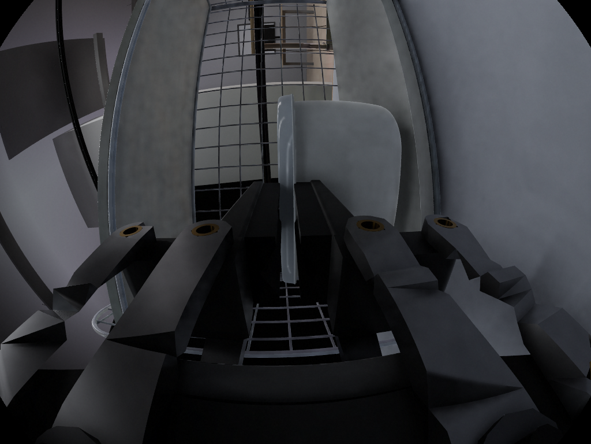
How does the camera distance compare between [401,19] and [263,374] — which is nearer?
[263,374]

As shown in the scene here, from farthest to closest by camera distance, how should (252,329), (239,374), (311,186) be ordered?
(252,329), (311,186), (239,374)

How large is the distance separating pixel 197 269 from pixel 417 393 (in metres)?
0.033

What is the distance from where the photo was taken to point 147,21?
112 millimetres

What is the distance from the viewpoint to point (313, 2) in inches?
9.58

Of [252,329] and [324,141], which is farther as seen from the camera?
[252,329]

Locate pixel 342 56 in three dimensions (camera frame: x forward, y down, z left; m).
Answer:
(0.217, -0.186, -0.053)

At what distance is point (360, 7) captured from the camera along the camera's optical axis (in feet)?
0.454

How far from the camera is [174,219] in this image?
20.5 centimetres

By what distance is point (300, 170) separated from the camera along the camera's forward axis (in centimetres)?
10.5

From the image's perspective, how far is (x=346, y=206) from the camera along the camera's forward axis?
11.1cm

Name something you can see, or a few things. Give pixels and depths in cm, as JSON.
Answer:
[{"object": "white snap-on lid", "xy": [287, 159], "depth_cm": 10.0}]

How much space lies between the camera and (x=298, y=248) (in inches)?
3.40

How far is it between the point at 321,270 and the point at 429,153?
96 mm

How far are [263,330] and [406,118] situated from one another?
1.076 meters

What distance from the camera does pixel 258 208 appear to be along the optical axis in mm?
74

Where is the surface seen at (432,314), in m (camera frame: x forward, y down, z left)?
(0.024, 0.011, -0.016)

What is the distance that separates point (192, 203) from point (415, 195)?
0.224m
